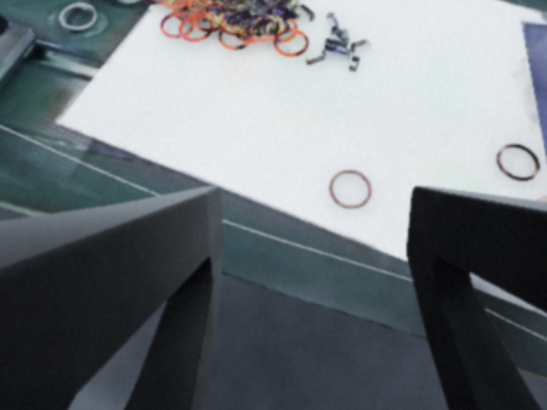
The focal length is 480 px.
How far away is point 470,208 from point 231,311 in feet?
3.462

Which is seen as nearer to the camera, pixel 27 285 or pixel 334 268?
pixel 27 285

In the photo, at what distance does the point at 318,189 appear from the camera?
27.2 cm

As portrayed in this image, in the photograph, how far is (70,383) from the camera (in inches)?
1.23

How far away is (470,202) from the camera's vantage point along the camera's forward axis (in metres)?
0.061

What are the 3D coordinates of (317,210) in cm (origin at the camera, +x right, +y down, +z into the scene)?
(2.4, 0.1, 26.8)

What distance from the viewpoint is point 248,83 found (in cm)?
30.0

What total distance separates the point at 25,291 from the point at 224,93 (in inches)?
11.17

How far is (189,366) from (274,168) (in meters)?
0.214

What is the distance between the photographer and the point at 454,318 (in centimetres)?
7.3

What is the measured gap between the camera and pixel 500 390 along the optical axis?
0.218 feet

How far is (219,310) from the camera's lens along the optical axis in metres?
1.088

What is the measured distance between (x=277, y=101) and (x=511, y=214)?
254mm

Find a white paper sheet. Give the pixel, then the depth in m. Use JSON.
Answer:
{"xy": [315, 116], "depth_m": 0.290}

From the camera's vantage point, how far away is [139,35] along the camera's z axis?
31.7 centimetres

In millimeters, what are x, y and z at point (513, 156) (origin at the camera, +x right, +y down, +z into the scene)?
(141, -30, 278)
